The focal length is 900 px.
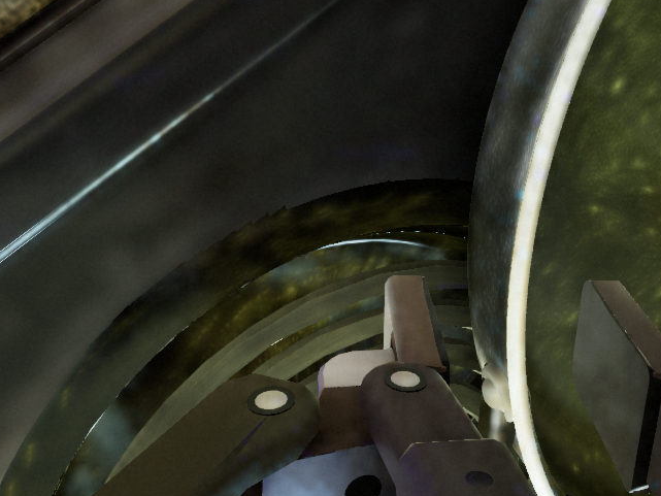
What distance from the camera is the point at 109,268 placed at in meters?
0.209

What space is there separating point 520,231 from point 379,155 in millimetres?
53

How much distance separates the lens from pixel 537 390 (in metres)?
0.277

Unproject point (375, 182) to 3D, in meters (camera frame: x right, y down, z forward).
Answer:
(0.012, -0.017, 0.237)

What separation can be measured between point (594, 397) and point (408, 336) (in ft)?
0.132

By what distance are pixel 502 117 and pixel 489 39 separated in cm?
3.9

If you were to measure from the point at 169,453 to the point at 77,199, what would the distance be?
0.347 feet

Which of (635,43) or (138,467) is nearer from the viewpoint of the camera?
(138,467)

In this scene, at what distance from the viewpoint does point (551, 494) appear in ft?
0.758

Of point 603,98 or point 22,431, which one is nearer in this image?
point 22,431

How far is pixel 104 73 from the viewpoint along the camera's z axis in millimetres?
188

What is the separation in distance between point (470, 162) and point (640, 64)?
0.055m

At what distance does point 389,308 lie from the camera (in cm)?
15.4

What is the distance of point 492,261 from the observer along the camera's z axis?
0.214 metres

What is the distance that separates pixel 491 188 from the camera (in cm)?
21.1

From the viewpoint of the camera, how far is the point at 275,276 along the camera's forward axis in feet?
0.880

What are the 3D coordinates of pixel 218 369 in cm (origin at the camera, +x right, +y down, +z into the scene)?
(-2.8, 3.0, 22.2)

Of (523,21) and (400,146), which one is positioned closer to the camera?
(523,21)

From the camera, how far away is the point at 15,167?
18.4 cm

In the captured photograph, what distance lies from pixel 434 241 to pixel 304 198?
0.233 feet

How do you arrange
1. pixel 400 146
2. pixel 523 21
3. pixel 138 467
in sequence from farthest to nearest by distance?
pixel 400 146
pixel 523 21
pixel 138 467

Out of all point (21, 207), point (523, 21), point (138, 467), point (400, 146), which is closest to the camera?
point (138, 467)

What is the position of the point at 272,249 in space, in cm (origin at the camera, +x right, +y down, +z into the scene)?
(-1.4, 0.0, 22.6)
